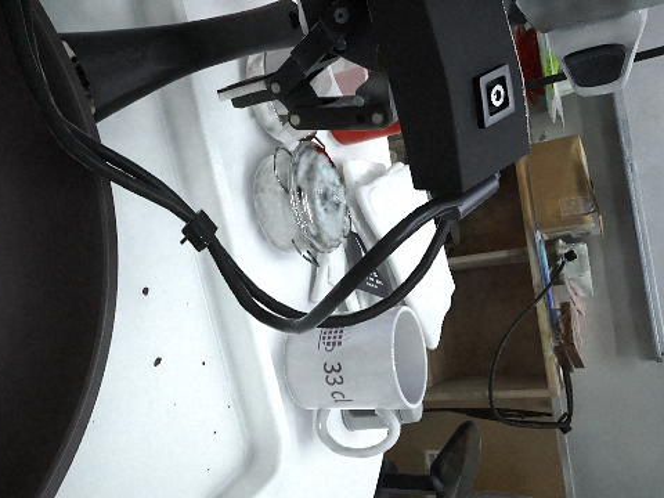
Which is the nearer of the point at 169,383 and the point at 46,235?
the point at 46,235

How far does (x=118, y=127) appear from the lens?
0.348m

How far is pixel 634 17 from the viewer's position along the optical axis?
213 mm

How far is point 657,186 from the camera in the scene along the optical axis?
158.6 cm

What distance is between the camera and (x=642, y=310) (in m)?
1.597

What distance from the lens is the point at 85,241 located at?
0.848ft

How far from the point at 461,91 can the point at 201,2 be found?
0.345 m

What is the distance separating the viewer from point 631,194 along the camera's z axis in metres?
1.569

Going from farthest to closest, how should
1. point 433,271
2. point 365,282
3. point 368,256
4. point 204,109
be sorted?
1. point 433,271
2. point 365,282
3. point 204,109
4. point 368,256

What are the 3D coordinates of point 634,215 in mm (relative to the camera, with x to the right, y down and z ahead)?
(799, -90, 1564)

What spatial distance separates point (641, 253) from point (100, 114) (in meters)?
1.578

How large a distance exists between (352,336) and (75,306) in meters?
0.246

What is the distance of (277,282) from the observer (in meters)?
0.492

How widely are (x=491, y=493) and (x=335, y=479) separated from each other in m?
0.810

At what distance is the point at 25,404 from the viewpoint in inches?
9.36

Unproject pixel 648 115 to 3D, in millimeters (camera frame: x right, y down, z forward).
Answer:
(856, -362, 1604)

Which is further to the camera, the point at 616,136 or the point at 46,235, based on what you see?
the point at 616,136
